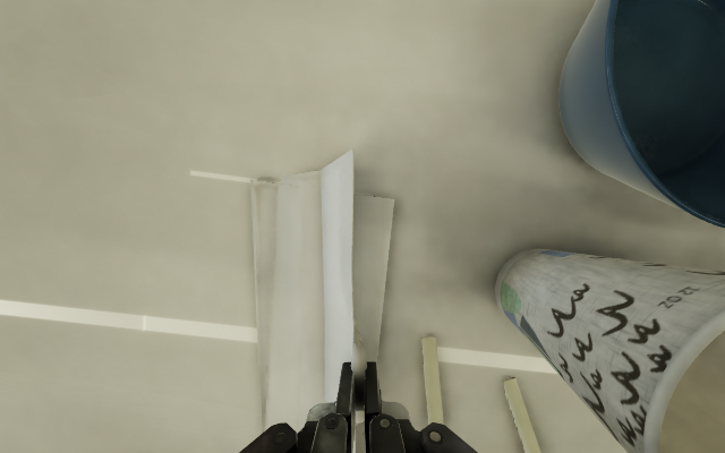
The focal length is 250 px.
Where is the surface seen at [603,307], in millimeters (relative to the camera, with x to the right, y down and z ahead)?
(96, 32, 102)

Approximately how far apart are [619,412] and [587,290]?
4.6 cm

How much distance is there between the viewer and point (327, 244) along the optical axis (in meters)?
0.17

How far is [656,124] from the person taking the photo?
17.0 centimetres

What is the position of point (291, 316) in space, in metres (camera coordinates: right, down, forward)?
(-0.052, 0.066, 0.187)

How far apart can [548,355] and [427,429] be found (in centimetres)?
7.6

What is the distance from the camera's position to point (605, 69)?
4.24 inches

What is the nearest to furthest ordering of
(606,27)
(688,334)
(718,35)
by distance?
1. (688,334)
2. (606,27)
3. (718,35)

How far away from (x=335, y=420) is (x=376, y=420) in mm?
16

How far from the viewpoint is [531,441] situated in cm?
19.3

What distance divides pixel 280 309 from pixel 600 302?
18.1 centimetres

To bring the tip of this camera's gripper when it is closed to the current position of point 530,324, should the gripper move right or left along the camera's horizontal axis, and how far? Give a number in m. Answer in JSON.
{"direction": "right", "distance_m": 0.094}

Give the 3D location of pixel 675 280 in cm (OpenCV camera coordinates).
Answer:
(11.3, 1.9, 9.2)

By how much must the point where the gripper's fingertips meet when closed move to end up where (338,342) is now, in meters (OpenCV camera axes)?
(-0.015, -0.009, 0.024)

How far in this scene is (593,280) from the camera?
0.379 feet

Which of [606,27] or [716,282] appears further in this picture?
[606,27]

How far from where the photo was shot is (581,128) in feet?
0.47

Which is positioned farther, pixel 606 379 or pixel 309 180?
pixel 309 180

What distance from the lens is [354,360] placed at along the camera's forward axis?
0.445ft

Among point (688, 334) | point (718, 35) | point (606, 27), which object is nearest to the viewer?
point (688, 334)

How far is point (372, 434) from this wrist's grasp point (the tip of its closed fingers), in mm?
50

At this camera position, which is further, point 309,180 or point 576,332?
point 309,180

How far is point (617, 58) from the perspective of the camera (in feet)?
0.54

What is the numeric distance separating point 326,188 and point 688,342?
15.9 centimetres

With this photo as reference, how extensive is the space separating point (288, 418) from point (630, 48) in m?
0.35

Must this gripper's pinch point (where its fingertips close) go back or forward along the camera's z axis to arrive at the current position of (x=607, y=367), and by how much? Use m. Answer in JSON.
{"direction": "back", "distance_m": 0.054}

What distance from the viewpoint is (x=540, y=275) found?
14.5 centimetres
